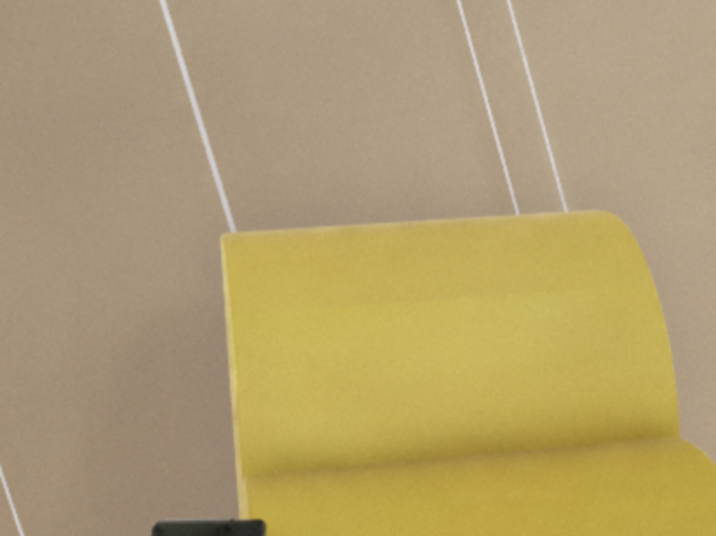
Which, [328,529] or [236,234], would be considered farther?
[236,234]

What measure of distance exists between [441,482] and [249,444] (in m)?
0.014

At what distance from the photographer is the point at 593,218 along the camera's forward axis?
0.116 m

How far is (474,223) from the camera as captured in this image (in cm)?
11.5

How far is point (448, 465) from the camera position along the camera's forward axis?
0.099 m

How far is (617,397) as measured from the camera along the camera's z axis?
0.342 ft

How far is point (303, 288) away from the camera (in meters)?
0.106

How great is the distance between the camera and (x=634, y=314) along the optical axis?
10.6cm

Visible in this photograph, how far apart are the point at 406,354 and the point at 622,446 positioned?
0.017 m

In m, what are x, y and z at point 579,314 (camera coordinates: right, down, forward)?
(0.016, 0.003, 0.106)

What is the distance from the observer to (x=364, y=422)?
0.102 meters

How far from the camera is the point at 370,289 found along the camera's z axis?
0.350ft

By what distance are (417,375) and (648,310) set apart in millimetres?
18

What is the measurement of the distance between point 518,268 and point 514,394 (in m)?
0.010

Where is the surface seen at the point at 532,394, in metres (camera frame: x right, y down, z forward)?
(0.012, 0.009, 0.104)

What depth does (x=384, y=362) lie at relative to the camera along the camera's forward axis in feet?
0.339

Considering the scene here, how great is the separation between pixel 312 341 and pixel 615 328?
22 millimetres

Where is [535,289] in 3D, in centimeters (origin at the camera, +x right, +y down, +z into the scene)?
(1.3, 0.2, 10.7)
